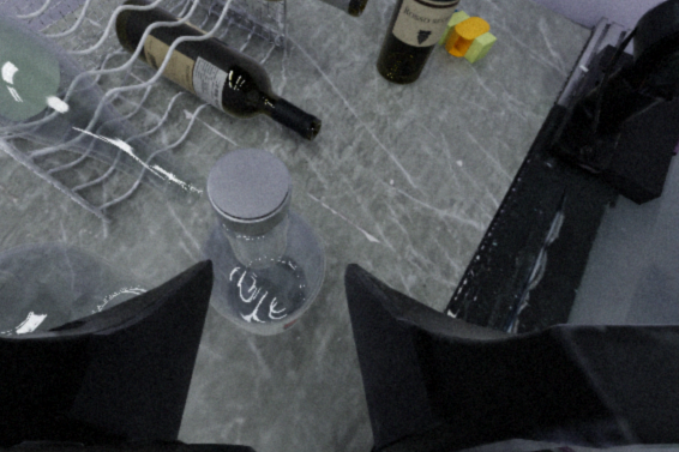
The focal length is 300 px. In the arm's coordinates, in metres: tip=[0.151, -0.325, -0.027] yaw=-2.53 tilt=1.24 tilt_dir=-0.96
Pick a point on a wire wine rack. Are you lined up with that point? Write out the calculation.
Wire wine rack: at (121, 89)
Going straight down, the gripper lands at: (277, 278)
Error right in the picture ≈ -0.150 m
Error up in the picture ≈ 0.188 m
Picture right, in the arm's axes = (cos(yaw), sin(yaw)) = (cos(-2.53), sin(-2.53)) = (-0.819, -0.574)
Picture up, in the arm's axes = (-sin(yaw), cos(yaw)) = (0.574, -0.819)
Move = error right × picture right + error up × picture up = -0.150 × (-0.819, -0.574) + 0.188 × (0.574, -0.819) = (0.231, -0.068) m
New position = tip + move = (0.151, -0.325) + (0.231, -0.068) = (0.382, -0.393) m
Length of the move = √(0.231² + (-0.068)²) = 0.241 m
Lined up (within 0.02 m)? 0.241 ≥ 0.02, so no
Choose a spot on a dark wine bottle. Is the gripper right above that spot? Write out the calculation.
Dark wine bottle: at (431, 13)
Going straight down, the gripper lands at: (277, 278)
Error right in the picture ≈ 0.179 m
Error up in the picture ≈ 0.339 m
Picture right, in the arm's axes = (cos(yaw), sin(yaw)) = (cos(-2.53), sin(-2.53)) = (-0.819, -0.574)
Picture up, in the arm's axes = (-sin(yaw), cos(yaw)) = (0.574, -0.819)
Move = error right × picture right + error up × picture up = 0.179 × (-0.819, -0.574) + 0.339 × (0.574, -0.819) = (0.048, -0.380) m
New position = tip + move = (0.151, -0.325) + (0.048, -0.380) = (0.199, -0.705) m
Length of the move = √(0.048² + (-0.380)²) = 0.383 m
Lined up (within 0.02 m)? 0.383 ≥ 0.02, so no
